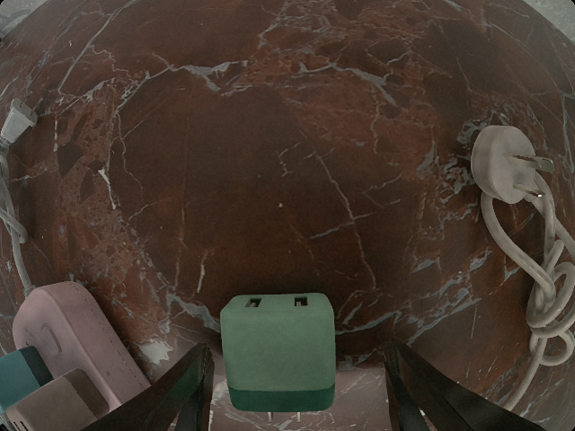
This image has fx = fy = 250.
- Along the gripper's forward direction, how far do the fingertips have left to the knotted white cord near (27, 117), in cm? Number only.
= 5.7
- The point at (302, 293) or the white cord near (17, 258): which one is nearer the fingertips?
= point at (302, 293)
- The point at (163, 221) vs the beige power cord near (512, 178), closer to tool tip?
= point at (163, 221)
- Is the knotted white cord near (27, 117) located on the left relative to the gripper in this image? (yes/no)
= Yes
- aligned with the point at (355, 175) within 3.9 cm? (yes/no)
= No
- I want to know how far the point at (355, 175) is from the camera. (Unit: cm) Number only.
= 10.3
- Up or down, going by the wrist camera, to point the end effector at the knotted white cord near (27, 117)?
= up
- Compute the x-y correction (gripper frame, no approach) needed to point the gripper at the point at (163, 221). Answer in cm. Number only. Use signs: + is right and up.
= (-6.3, 4.6)
